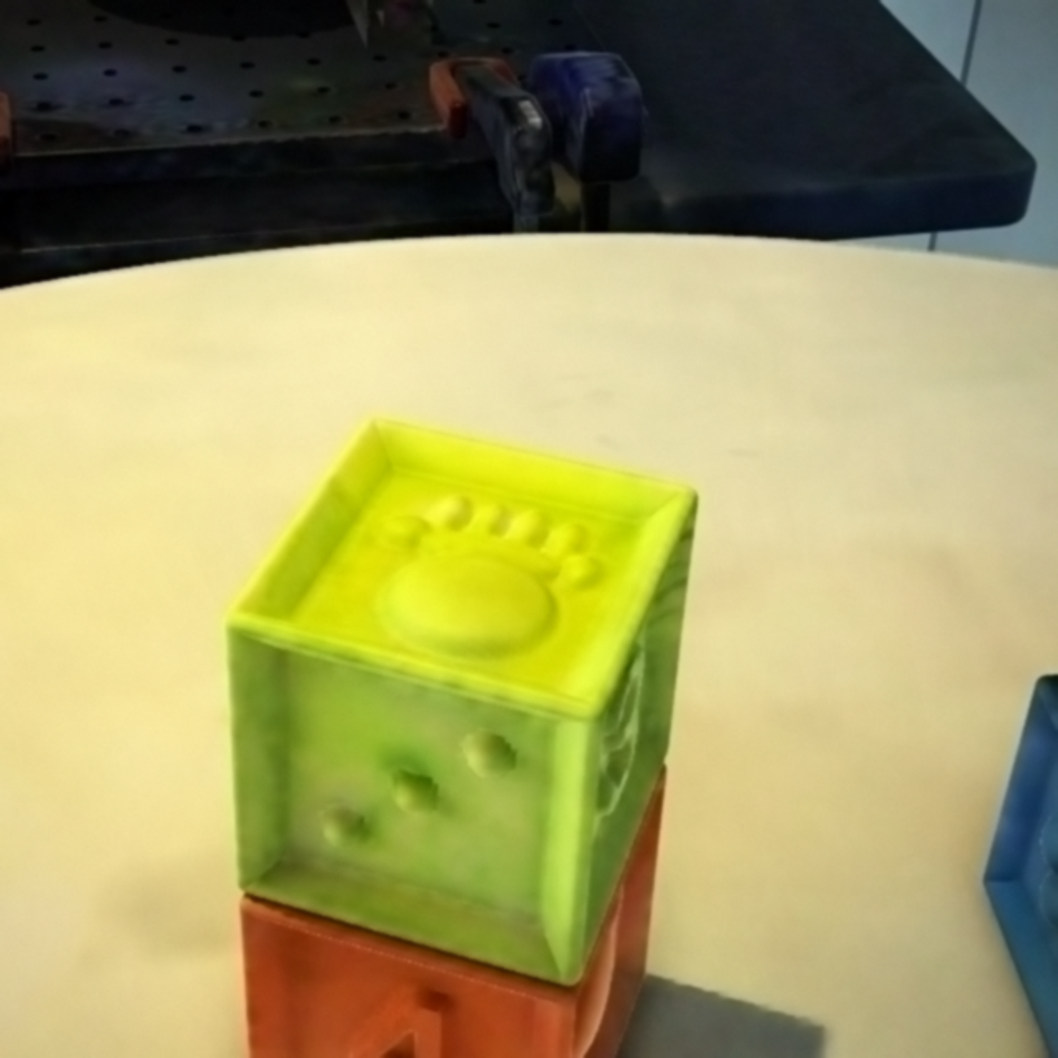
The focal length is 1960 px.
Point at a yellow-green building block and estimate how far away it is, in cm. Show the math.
Pixel: (465, 794)
Opposite edges: (390, 935), (499, 444)
Size in the image = √((499 − 390)² + (935 − 444)²) = 503 px
Physical size ≈ 7.5 cm
Distance from the camera = focal length × physical size ÷ size in the image = 1960 × 7.5 ÷ 503 = 29.2 cm
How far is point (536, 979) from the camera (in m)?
0.29
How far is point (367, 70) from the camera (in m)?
0.74
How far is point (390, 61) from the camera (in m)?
0.75
